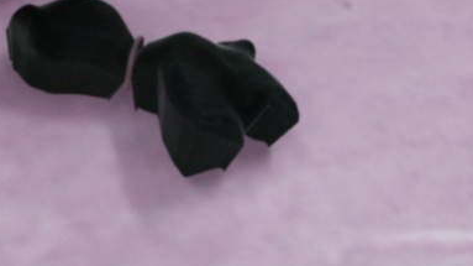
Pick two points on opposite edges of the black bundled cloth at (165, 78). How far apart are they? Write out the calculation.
True size ≈ 13.2 cm
Edge pixels: (40, 5), (273, 142)
Size in pixels = √((273 - 40)² + (142 - 5)²) = 270 px
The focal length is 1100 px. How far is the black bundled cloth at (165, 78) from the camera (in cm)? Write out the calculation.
Distance = focal length × true size / size in pixels = 1100 × 13.2 / 270 = 53.8 cm
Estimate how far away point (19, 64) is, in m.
0.55
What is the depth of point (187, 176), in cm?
52.8
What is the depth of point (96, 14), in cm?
53.2
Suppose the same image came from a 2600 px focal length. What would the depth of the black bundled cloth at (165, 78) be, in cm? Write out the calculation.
Distance = focal length × true size / size in pixels = 2600 × 13.2 / 270 = 127.1 cm
